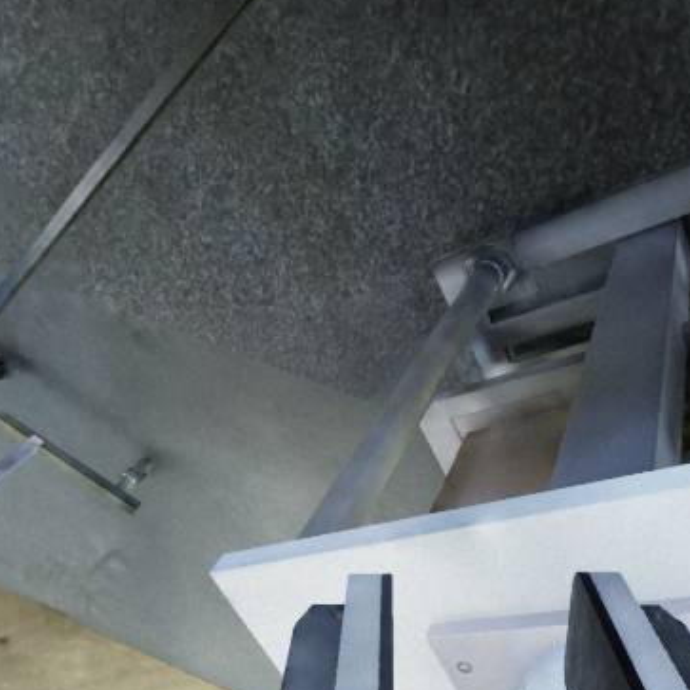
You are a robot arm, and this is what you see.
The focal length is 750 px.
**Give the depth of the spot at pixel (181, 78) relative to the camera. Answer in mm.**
~1085 mm

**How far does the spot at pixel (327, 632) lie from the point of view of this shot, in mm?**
~96 mm

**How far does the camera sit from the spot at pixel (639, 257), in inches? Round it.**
~37 in

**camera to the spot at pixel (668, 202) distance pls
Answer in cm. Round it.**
~99 cm

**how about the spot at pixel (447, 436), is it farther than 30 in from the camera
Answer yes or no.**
yes

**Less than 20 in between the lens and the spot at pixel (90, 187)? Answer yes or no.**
no

